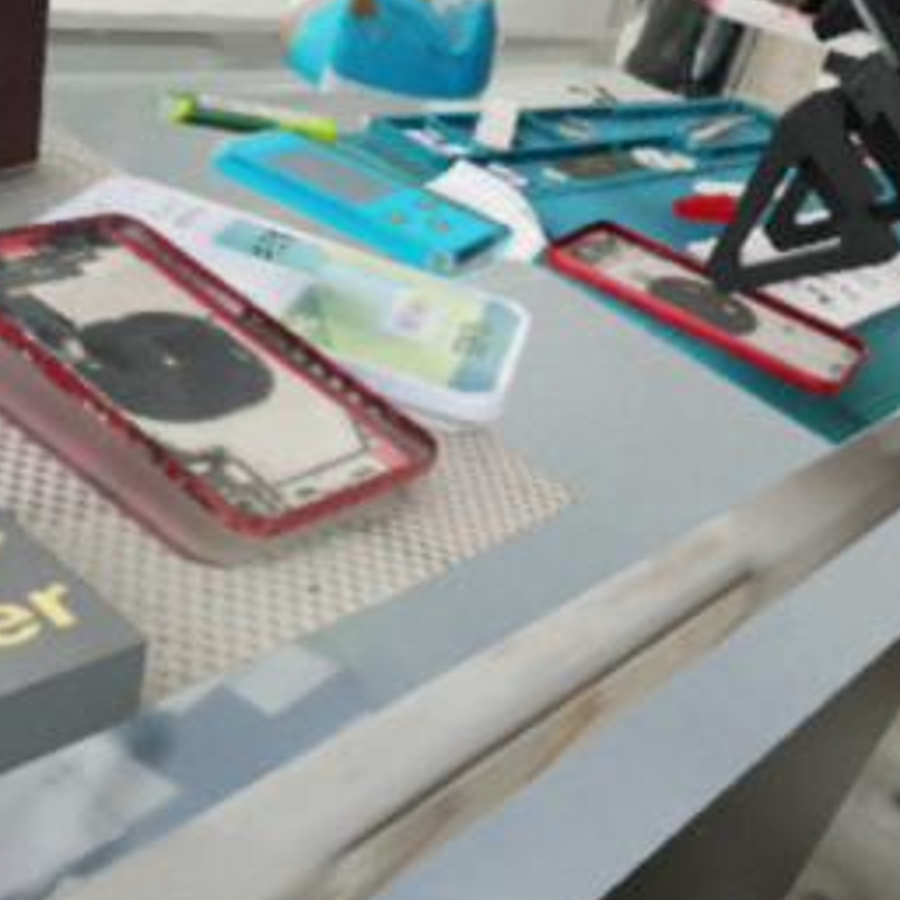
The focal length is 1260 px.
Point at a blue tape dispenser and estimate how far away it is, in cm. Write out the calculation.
Pixel: (327, 36)
Endpoints: (287, 15), (496, 38)
Span in pixels = √((496 − 287)² + (38 − 15)²) = 210 px
True span ≈ 12.0 cm
Depth = focal length × true span ÷ span in pixels = 1260 × 12.0 ÷ 210 = 72.0 cm
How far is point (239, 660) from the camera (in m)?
0.298
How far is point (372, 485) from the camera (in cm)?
35.0
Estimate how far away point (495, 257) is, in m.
0.549
